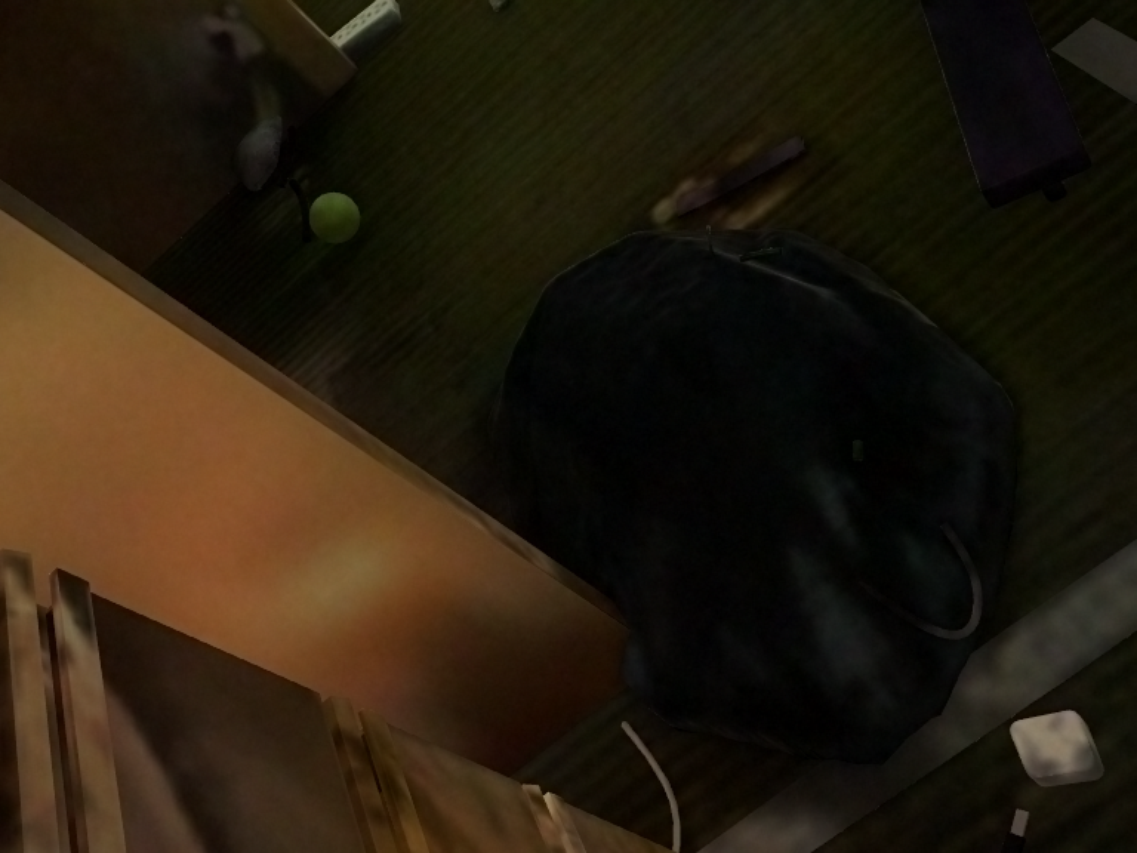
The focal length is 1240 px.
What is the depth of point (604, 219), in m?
1.362
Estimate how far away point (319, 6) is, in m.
2.014
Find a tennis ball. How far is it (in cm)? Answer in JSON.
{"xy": [335, 213], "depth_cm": 158.3}
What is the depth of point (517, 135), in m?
1.530
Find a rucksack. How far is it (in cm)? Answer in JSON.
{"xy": [853, 445], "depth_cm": 89.2}
